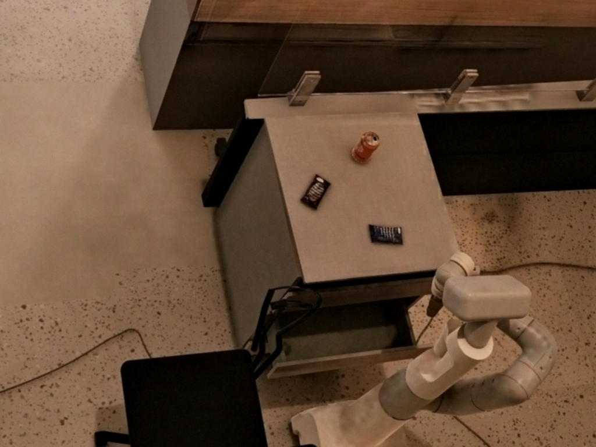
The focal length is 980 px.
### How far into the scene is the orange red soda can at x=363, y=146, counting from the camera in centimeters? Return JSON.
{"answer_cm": 339}

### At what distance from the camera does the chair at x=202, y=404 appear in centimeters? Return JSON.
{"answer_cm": 330}

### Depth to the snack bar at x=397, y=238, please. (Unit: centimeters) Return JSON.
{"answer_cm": 337}

